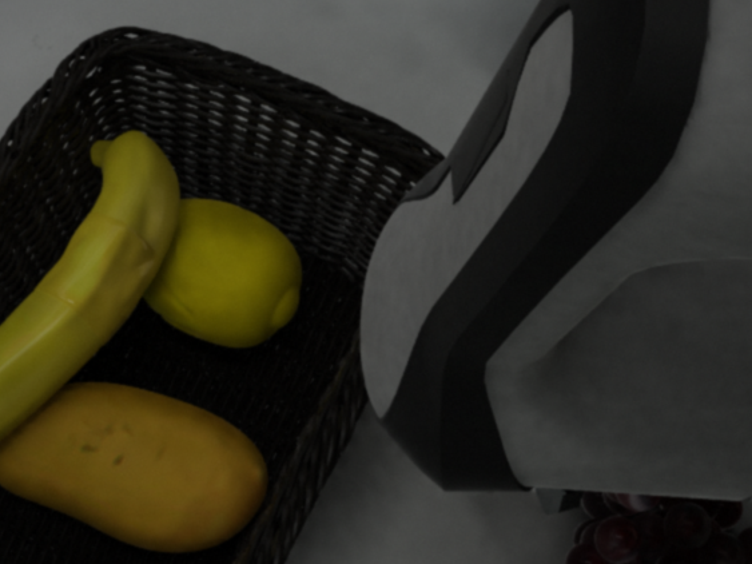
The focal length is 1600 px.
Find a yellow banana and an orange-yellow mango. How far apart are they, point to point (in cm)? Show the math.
Yellow banana: at (75, 296), depth ~ 66.8 cm
Orange-yellow mango: at (134, 479), depth ~ 65.4 cm
Gap in the image plane ~ 7.8 cm
Depth gap = 66.8 - 65.4 = 1.4 cm
Distance = sqrt(gap in the image plane**2 + depth gap**2) = sqrt(7.8**2 + 1.4**2) = 7.9 cm
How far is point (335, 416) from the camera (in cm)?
63.2
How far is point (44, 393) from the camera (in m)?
0.67
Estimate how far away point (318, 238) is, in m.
0.77
